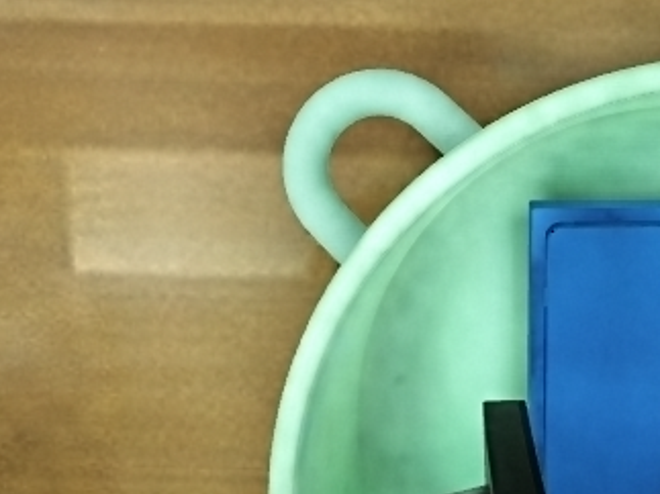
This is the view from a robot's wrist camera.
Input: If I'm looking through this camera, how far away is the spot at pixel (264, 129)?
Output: The depth of the spot at pixel (264, 129) is 22.5 centimetres.
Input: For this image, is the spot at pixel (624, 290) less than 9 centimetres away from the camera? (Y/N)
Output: N
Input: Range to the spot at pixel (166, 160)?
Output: From where the picture was taken, the spot at pixel (166, 160) is about 22.8 centimetres away.
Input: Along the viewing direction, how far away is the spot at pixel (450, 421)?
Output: From the lens, the spot at pixel (450, 421) is about 23.0 centimetres away.
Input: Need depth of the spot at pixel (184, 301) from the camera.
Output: Relative to the camera, the spot at pixel (184, 301) sits at a depth of 23.5 centimetres.
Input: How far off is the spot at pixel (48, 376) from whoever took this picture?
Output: The distance from the camera to the spot at pixel (48, 376) is 24.2 centimetres.
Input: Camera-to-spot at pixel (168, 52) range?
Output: The depth of the spot at pixel (168, 52) is 22.3 centimetres.
